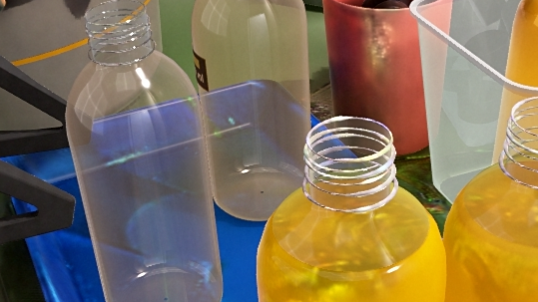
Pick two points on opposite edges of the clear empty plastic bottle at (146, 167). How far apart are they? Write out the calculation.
Physical size ≈ 5.9 cm
Edges: (76, 176), (207, 160)
Size in the image = √((207 − 76)² + (176 − 160)²) = 132 px
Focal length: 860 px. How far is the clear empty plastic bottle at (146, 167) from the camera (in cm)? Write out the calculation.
Distance = focal length × physical size / size in the image = 860 × 5.9 / 132 = 38.4 cm
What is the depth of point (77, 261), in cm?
49.6
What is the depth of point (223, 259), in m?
0.483
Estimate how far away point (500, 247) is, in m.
0.266
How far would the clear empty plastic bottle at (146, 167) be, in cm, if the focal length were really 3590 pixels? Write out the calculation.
Distance = focal length × physical size / size in the image = 3590 × 5.9 / 132 = 160.5 cm
